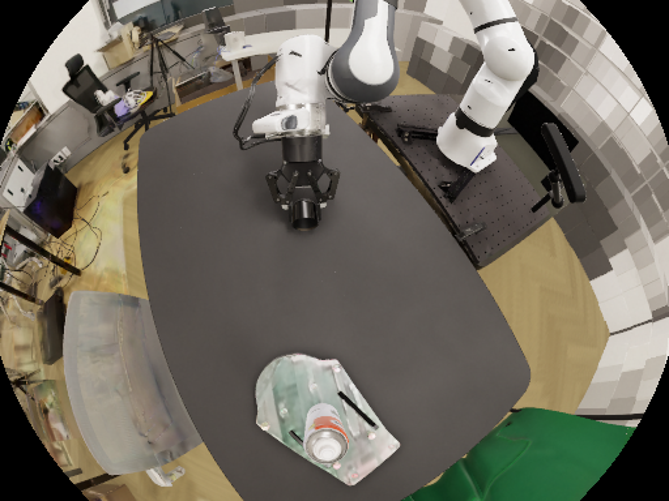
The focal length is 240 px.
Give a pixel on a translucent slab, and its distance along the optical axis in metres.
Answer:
(275, 397), 0.348 metres

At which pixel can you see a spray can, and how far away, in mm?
(323, 436), 212 mm

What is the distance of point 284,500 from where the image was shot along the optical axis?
0.891 ft

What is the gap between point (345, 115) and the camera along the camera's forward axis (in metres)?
0.687

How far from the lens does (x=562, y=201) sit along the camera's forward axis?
414 millimetres

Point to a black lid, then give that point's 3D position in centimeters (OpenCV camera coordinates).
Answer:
[309,222], at (-5.4, -5.9, 50.4)

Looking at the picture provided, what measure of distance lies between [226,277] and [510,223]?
29.23 inches

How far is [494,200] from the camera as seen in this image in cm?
59.3

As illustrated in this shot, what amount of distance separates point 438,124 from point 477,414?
861 mm

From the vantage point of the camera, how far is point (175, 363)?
36.6cm

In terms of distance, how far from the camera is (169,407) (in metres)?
0.487

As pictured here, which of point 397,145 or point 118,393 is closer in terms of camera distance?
point 118,393

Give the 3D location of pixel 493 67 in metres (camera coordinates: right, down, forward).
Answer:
(0.304, -0.352, 0.295)

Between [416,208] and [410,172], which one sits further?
[410,172]

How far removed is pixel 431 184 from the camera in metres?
0.586

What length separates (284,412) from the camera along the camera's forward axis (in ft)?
1.106

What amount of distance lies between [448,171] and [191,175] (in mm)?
716

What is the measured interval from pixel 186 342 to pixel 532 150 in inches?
55.71

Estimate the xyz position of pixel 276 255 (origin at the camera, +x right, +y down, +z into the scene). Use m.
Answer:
(-0.117, 0.009, 0.477)

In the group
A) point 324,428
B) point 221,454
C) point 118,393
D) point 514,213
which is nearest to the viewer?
point 324,428
